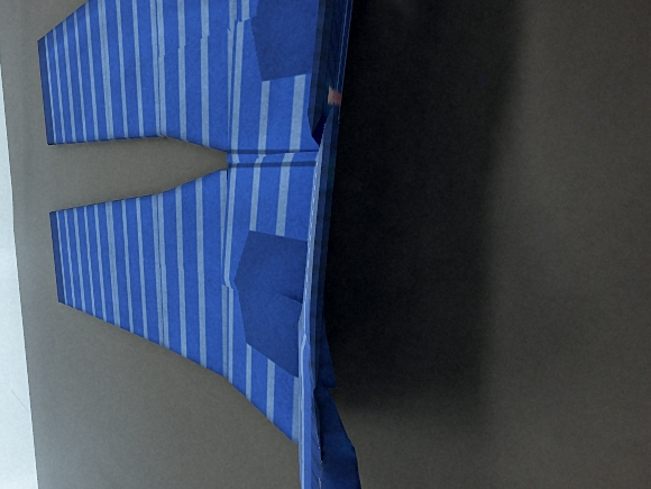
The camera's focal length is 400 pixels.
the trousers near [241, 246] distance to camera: 238 millimetres
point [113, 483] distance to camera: 424 millimetres
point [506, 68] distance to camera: 152 millimetres
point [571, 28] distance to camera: 139 millimetres
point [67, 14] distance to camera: 389 millimetres
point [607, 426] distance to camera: 138 millimetres
